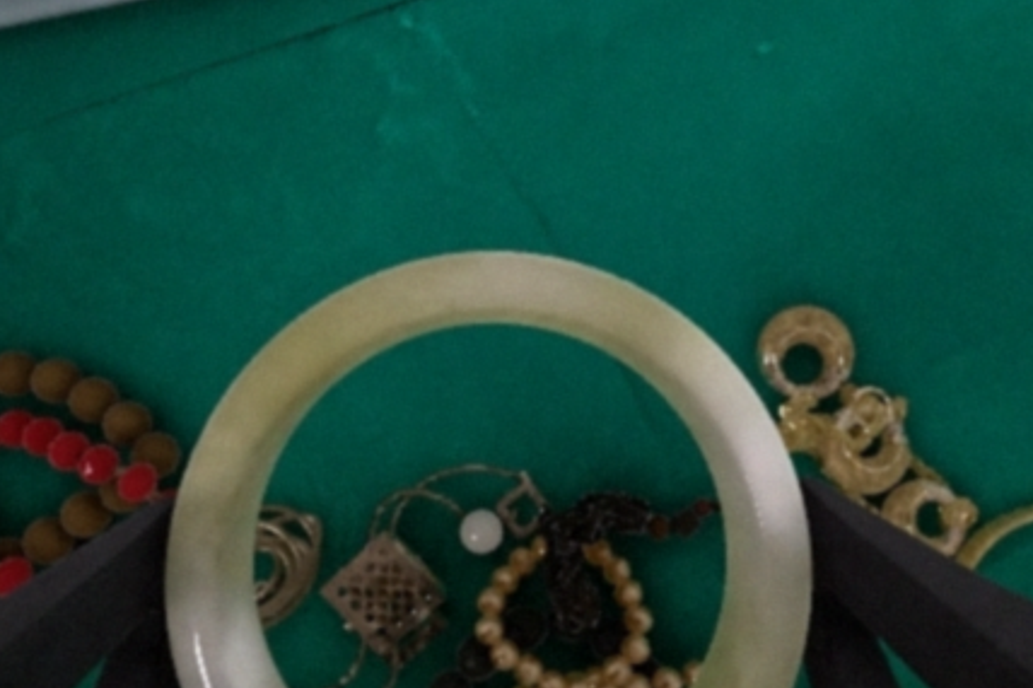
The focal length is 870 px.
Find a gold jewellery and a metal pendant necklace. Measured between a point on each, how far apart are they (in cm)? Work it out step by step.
Gold jewellery: pixel (838, 440), depth ≈ 23.7 cm
Metal pendant necklace: pixel (380, 640), depth ≈ 22.4 cm
Offset across the image ≈ 13.3 cm
Depth offset = 23.7 - 22.4 = 1.3 cm
Straight-line distance = √(offset across the image² + depth offset²) = √(13.3² + 1.3²) = 13.4 cm
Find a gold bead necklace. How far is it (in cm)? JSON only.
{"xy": [503, 580], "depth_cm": 22.8}
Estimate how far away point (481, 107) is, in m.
0.257
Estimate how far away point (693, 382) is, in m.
0.105
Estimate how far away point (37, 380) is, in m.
0.232
